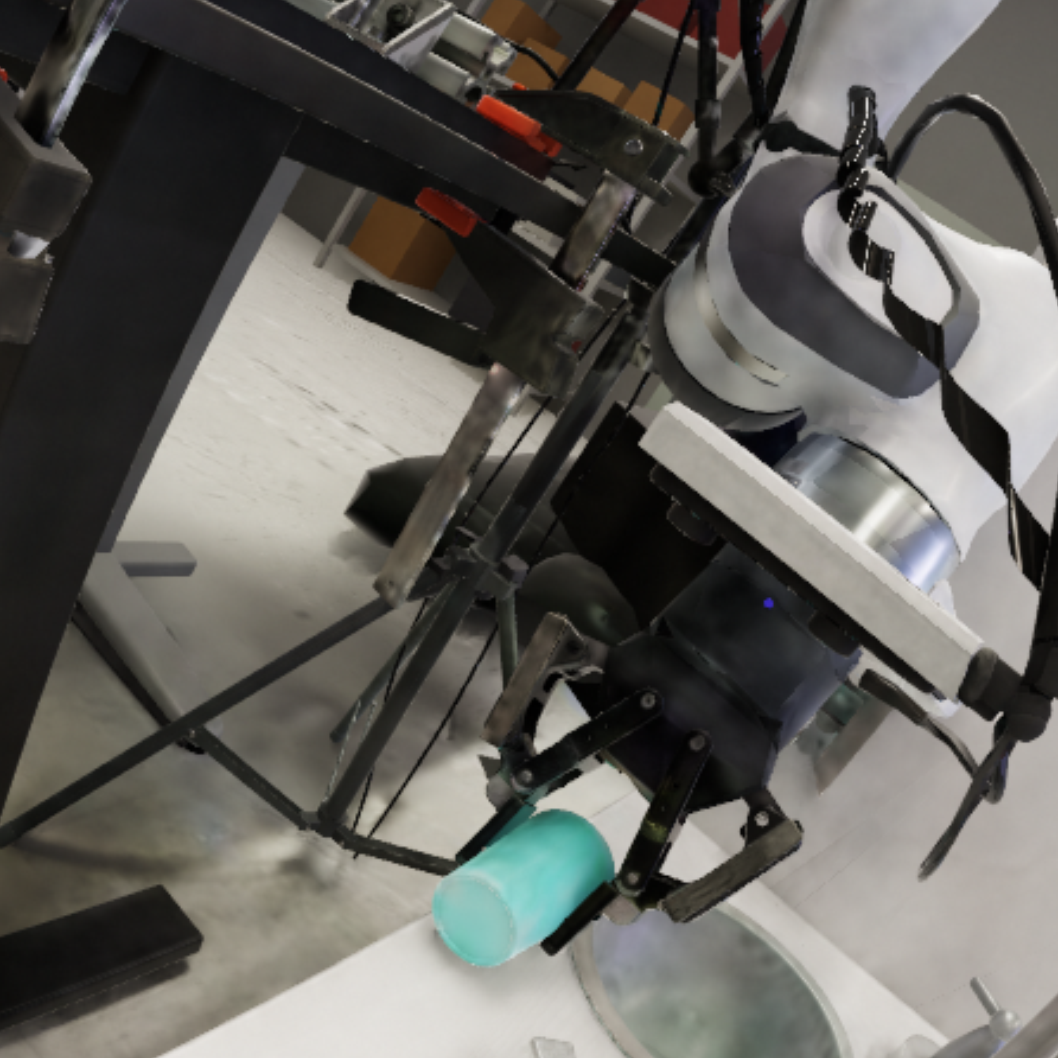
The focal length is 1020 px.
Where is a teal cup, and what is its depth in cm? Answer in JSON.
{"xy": [537, 888], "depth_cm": 36.0}
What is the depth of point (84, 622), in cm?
111.3
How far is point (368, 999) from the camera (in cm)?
32.3
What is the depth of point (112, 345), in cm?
38.1
